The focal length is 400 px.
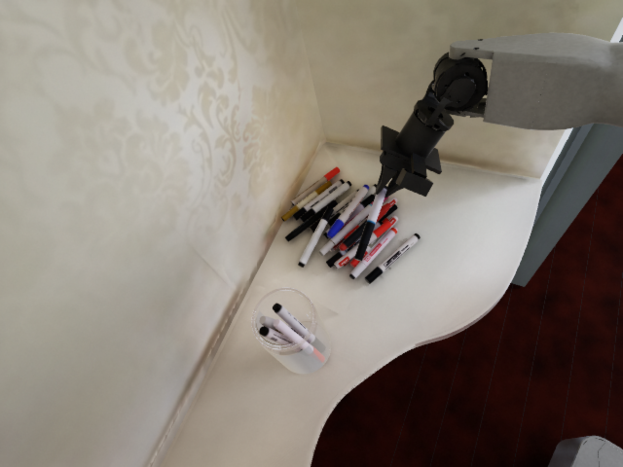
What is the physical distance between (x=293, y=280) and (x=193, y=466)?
1.184ft

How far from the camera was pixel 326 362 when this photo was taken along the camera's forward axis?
0.704 metres

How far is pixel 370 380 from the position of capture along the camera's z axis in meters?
1.499

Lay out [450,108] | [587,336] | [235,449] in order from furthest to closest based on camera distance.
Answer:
1. [587,336]
2. [235,449]
3. [450,108]

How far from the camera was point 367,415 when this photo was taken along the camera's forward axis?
1.442m

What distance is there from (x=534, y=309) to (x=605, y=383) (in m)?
0.314

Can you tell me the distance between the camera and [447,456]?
4.384 feet

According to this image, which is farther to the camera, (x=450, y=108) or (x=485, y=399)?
(x=485, y=399)

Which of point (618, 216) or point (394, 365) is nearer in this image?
point (394, 365)

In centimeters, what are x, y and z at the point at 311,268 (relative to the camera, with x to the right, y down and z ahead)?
(-0.1, 7.0, 80.2)

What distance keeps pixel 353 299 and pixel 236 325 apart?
0.768ft

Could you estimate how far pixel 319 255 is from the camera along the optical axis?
2.665 feet

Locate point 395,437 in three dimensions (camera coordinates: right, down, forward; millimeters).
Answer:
(296, 717, 1392)

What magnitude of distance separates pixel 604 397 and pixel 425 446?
2.039 feet

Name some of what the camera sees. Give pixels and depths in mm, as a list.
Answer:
- blue capped marker (347, 215): 812 mm
- black capped white marker (308, 254): 801 mm

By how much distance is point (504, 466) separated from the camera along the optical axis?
1294 millimetres

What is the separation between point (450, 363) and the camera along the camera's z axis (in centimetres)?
147.9

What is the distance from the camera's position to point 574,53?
443mm
